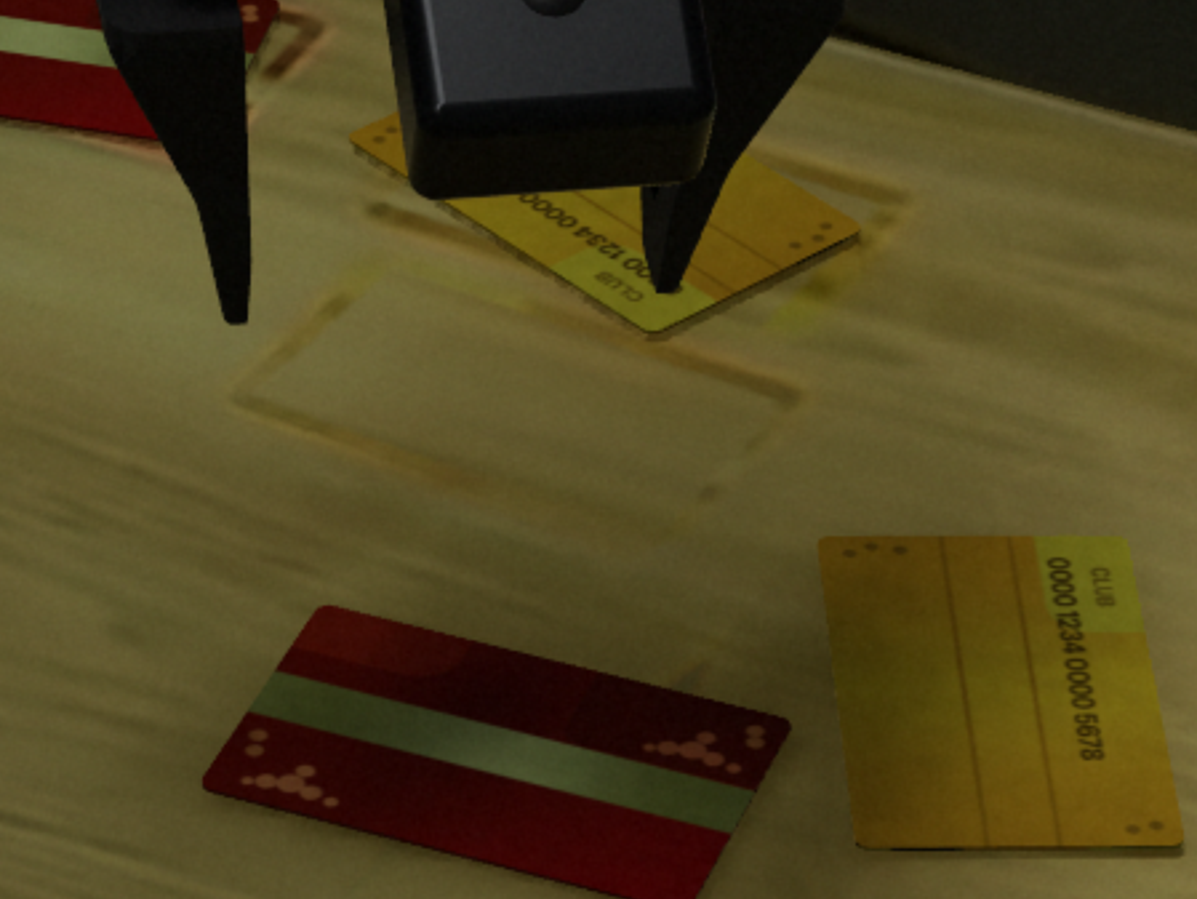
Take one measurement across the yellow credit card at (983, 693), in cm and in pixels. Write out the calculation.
True span ≈ 5.5 cm
Opposite edges: (834, 693), (1156, 693)
Span in pixels = 1156 - 834 = 322 px
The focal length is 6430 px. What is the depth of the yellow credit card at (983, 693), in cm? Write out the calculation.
Depth = focal length × true span / span in pixels = 6430 × 5.5 / 322 = 109.8 cm
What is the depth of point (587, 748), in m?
1.08
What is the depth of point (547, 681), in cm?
109.4
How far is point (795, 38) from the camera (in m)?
0.97
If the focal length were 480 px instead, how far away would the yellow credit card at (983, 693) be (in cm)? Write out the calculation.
Depth = focal length × true span / span in pixels = 480 × 5.5 / 322 = 8.2 cm
